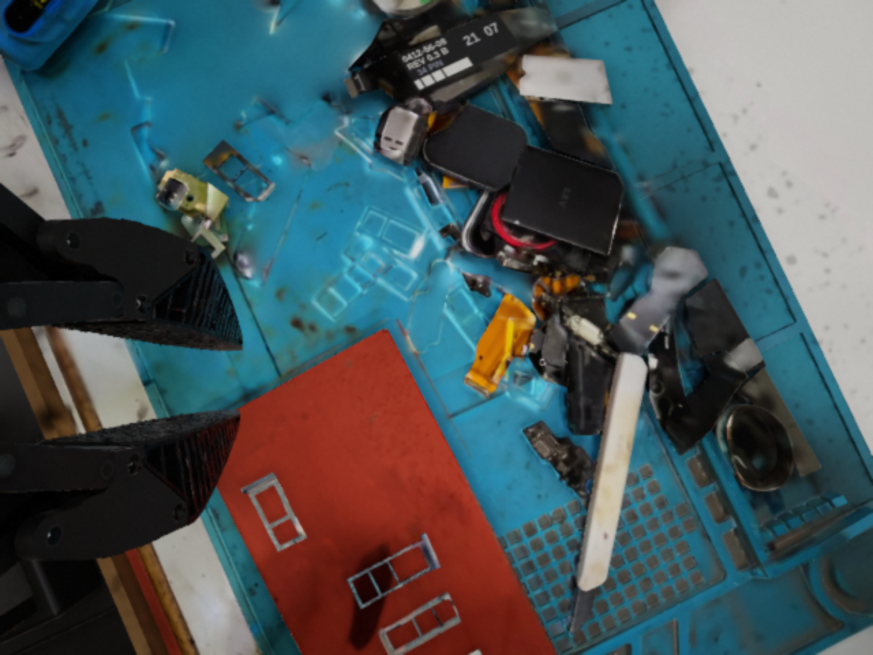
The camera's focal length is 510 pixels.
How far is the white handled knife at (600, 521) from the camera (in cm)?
23.6
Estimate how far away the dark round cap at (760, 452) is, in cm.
22.8
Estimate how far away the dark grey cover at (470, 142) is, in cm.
24.3
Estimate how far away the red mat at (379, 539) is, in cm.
23.0
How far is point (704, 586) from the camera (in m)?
0.242
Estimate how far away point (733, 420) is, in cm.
23.9
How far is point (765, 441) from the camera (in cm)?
23.8
